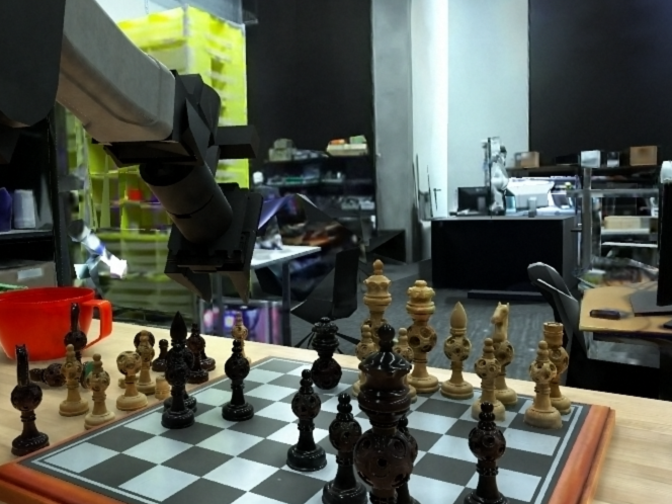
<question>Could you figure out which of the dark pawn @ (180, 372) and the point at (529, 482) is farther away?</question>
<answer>the dark pawn @ (180, 372)</answer>
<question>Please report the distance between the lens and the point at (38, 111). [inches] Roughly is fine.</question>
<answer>about 10 inches</answer>
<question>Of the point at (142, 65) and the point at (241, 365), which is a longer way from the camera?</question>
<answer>the point at (241, 365)</answer>
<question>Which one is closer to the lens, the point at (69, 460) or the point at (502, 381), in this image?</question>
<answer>the point at (69, 460)</answer>
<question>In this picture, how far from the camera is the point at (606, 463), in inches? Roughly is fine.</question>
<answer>about 20 inches</answer>
